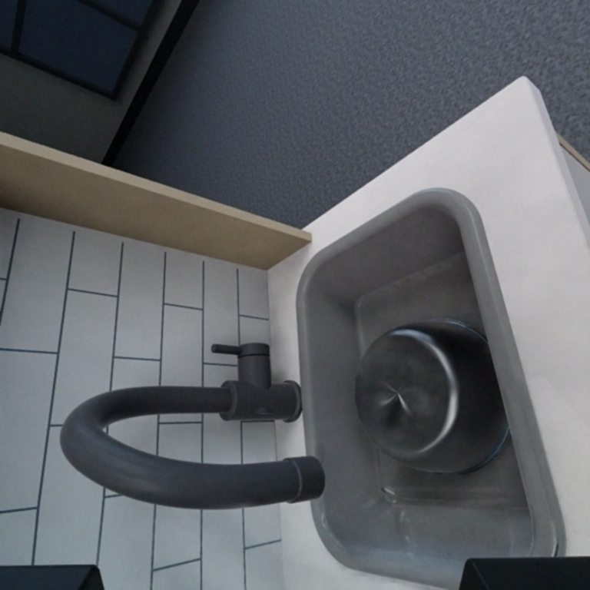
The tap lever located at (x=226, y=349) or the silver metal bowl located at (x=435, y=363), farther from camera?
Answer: Looking at the tap lever located at (x=226, y=349) and the silver metal bowl located at (x=435, y=363), the one further back is the tap lever.
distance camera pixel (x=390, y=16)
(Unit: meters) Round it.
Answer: Pixel (x=390, y=16) sits 1.31 meters from the camera.
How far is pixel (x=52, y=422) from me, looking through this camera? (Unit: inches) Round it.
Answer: Pixel (x=52, y=422) has a depth from the camera of 11 inches.
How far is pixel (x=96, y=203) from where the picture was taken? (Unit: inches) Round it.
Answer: The estimated depth of pixel (x=96, y=203) from the camera is 12 inches.
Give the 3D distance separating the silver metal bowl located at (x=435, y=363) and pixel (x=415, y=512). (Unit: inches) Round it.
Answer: Measured in 3D, the distance from the silver metal bowl located at (x=435, y=363) to pixel (x=415, y=512) is 5 inches.
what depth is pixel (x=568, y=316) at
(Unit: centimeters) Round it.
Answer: The range from the camera to pixel (x=568, y=316) is 21 centimeters.
